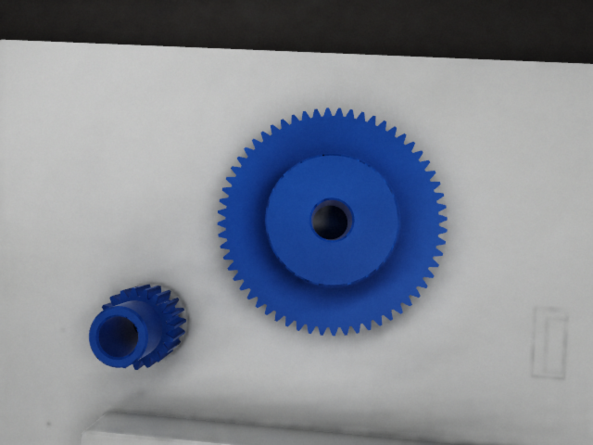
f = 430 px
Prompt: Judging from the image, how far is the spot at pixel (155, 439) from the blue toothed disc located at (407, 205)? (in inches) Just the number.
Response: 3.6

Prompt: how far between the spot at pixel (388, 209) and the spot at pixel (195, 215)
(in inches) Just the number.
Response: 2.3

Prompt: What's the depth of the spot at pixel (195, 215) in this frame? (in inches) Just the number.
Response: 5.2

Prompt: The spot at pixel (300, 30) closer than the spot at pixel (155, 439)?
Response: no

